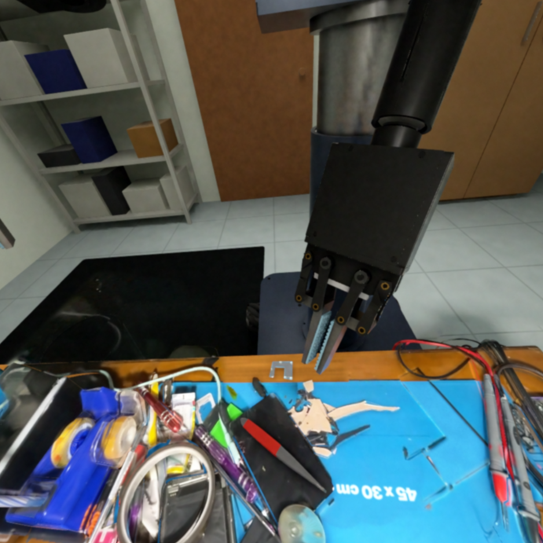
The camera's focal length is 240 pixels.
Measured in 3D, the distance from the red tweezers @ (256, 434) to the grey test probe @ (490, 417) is 26.0cm.
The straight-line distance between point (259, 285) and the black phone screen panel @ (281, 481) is 109.2cm.
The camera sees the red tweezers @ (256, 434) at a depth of 28.0cm.
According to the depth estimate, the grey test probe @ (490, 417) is 27.8cm from the camera.
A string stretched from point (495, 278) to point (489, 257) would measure 18.1cm.
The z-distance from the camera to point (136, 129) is 155.8cm.
